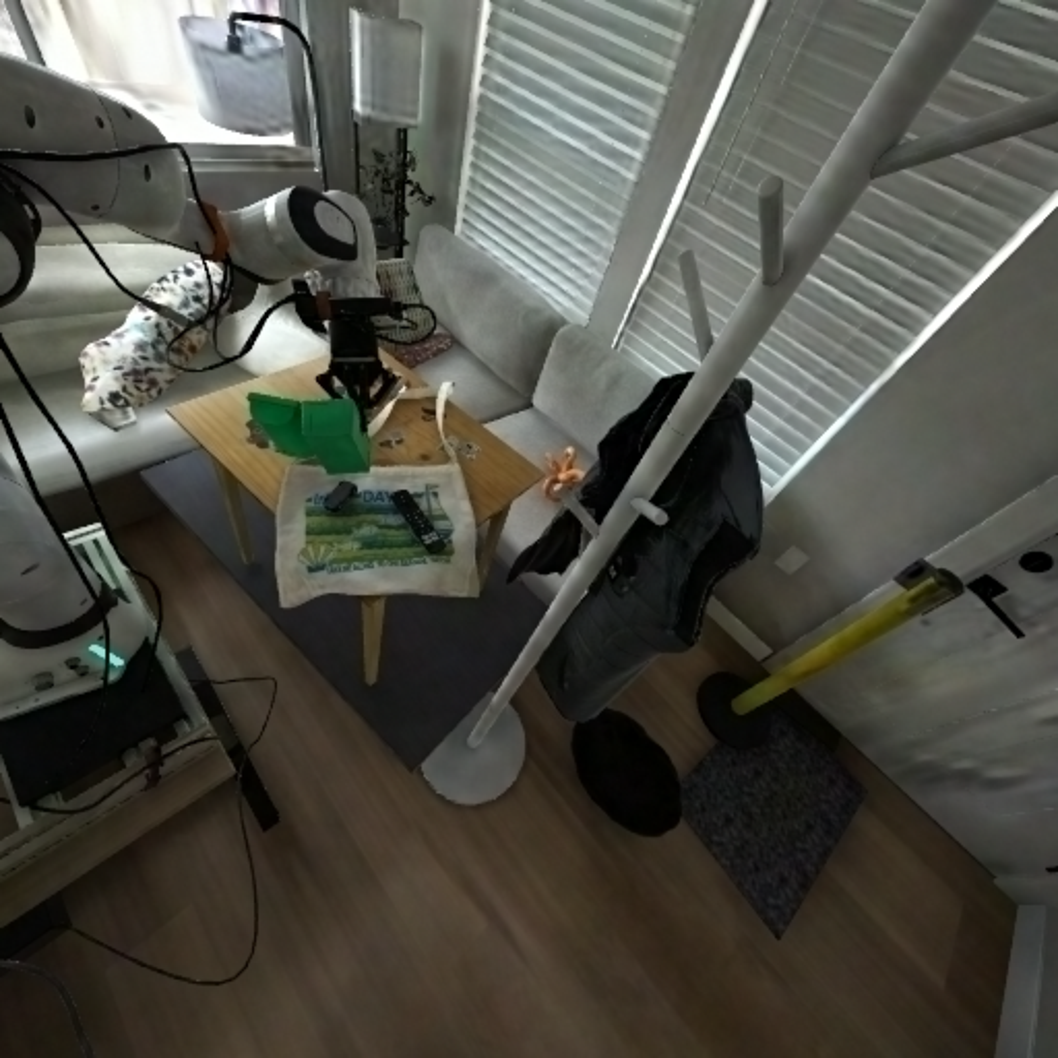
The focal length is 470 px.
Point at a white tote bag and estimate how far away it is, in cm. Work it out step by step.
Location: (304, 569)
Endpoints: (279, 500), (466, 488)
Span in pixels = sqrt((466 - 279)^2 + (500 - 488)^2) = 187 px
True span ≈ 34.6 cm
Depth = focal length * true span / span in pixels = 470 * 34.6 / 187 = 87.0 cm
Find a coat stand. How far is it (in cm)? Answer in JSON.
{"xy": [868, 139], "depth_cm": 34.9}
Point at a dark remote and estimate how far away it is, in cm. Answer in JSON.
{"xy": [410, 511], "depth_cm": 89.7}
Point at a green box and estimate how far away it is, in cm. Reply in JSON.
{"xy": [306, 430], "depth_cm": 70.8}
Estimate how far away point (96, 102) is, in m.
0.42
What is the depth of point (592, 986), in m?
1.28
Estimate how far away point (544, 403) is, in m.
2.01
